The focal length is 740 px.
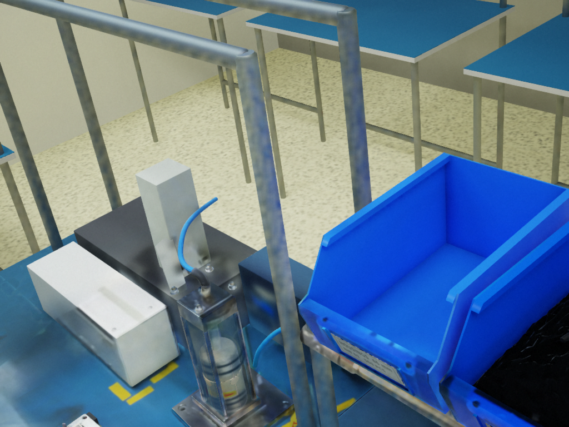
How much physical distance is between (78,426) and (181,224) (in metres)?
0.387

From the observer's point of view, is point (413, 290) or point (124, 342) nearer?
point (413, 290)

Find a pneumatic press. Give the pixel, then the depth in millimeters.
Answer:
(220, 322), 1122 millimeters

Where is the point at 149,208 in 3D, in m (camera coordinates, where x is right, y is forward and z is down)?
(-0.244, 1.351, -0.010)

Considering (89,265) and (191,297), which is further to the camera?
(89,265)

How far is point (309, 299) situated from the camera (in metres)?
0.953

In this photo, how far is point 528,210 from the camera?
101.8 centimetres

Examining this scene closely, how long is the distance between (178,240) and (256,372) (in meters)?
0.277

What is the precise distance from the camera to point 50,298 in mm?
1493

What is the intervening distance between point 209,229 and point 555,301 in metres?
0.776

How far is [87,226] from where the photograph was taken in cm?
160.7

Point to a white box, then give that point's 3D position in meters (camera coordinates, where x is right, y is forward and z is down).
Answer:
(122, 314), at (-0.291, 1.340, 0.181)

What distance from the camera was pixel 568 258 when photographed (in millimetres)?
924

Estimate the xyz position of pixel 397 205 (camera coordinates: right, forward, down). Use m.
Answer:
(0.157, 1.036, -0.010)

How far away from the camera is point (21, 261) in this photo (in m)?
1.758

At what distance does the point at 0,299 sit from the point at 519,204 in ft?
3.758

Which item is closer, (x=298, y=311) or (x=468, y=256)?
(x=468, y=256)

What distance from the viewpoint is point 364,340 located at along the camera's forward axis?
878 mm

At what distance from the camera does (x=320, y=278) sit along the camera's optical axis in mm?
961
